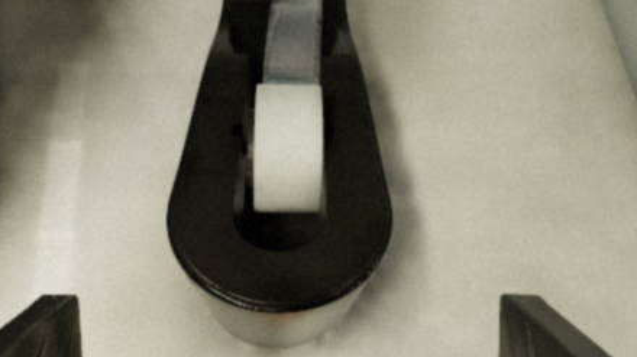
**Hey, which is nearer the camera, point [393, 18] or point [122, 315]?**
Point [122, 315].

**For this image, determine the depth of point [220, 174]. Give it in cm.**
20 cm.

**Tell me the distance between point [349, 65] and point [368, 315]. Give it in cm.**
9 cm.

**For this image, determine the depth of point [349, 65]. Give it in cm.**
23 cm.

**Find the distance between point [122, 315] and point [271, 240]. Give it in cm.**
6 cm.

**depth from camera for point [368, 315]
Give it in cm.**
24 cm.

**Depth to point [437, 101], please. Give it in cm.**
29 cm.

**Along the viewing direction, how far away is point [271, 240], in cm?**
23 cm.

